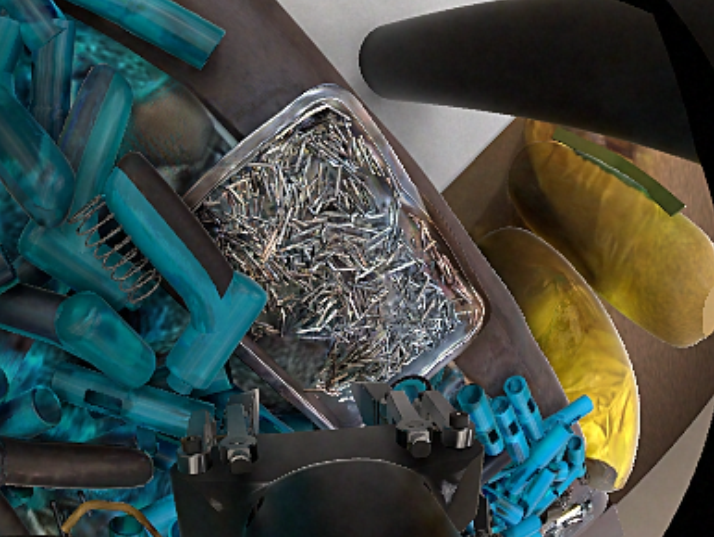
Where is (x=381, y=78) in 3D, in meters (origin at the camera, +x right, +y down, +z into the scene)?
(0.043, -0.274, 0.601)

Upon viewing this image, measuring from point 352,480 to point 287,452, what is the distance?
0.155 feet

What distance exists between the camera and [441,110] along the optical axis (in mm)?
727

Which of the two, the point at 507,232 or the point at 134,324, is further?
the point at 507,232

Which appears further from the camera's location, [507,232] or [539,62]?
[507,232]

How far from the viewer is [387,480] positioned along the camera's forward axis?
8.1 centimetres

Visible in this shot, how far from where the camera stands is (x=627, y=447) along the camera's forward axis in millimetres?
751

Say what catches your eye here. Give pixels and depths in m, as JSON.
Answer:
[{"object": "yellow sack", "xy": [565, 184], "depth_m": 0.988}, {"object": "metal tray", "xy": [361, 124], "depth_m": 0.285}, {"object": "teal pistol grip handle", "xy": [152, 208], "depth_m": 0.219}]

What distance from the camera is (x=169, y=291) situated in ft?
0.868

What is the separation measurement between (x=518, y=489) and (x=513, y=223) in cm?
83.8

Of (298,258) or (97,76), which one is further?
(298,258)

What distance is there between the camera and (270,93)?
0.926 feet

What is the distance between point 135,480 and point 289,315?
16.1 cm

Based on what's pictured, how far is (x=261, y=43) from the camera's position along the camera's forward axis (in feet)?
0.879

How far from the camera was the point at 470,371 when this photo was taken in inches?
18.08

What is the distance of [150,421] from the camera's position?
25.8 cm

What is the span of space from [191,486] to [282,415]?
269mm

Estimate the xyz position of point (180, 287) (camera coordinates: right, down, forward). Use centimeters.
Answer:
(-10.2, 1.0, 24.1)
